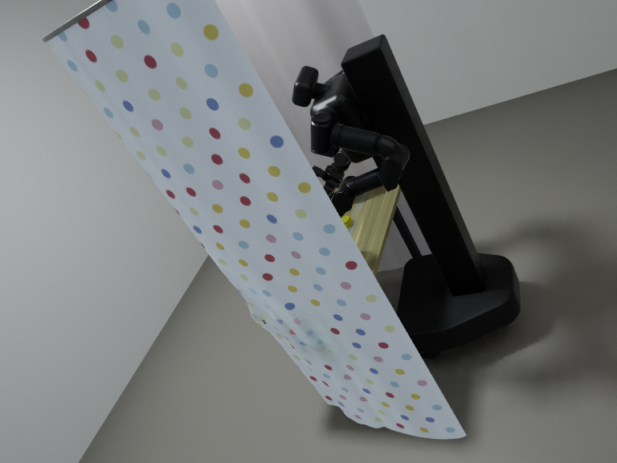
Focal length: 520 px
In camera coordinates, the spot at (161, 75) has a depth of five feet.
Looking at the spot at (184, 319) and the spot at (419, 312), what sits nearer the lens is the spot at (419, 312).
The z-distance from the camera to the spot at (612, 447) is seven feet.
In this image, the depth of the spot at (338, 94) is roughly seven feet.
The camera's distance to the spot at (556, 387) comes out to seven feet.
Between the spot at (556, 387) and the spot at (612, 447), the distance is one foot.
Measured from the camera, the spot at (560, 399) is seven feet away.
